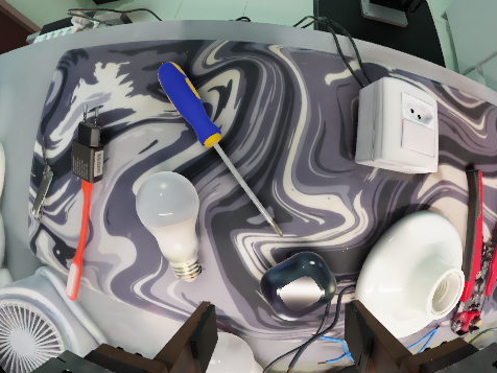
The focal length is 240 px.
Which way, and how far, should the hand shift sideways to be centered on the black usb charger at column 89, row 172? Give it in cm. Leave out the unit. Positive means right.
-18.4
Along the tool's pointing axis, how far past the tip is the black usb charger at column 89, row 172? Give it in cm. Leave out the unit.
6.4
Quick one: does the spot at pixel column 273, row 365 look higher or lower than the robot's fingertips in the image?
Lower
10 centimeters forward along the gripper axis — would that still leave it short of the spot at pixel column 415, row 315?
No
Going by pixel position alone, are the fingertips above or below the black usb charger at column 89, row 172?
Below
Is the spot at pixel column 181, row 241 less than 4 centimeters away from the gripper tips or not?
No
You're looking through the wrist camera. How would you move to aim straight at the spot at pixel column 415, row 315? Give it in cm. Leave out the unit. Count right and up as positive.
(+13.5, -5.6)
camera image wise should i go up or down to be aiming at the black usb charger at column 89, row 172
up
